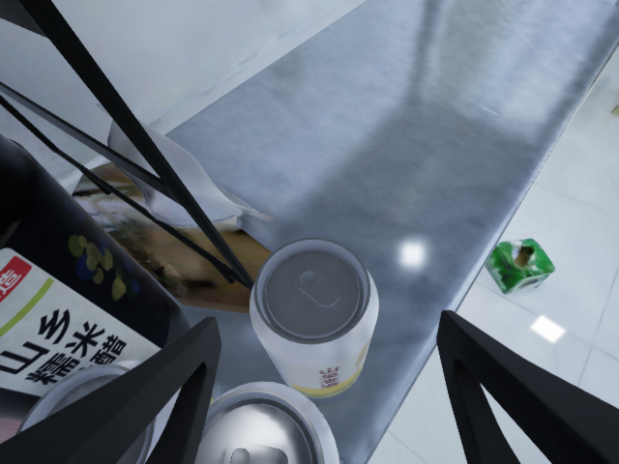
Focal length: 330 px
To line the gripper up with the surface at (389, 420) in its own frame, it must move fourteen centimetres down.
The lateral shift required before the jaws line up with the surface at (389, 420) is five centimetres to the right.
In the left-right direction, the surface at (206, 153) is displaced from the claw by fourteen centimetres to the left.
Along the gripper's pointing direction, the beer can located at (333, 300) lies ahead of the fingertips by four centimetres.
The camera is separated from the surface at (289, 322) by fifteen centimetres.
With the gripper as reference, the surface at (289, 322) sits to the left.
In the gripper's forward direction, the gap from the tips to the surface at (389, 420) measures six centimetres.
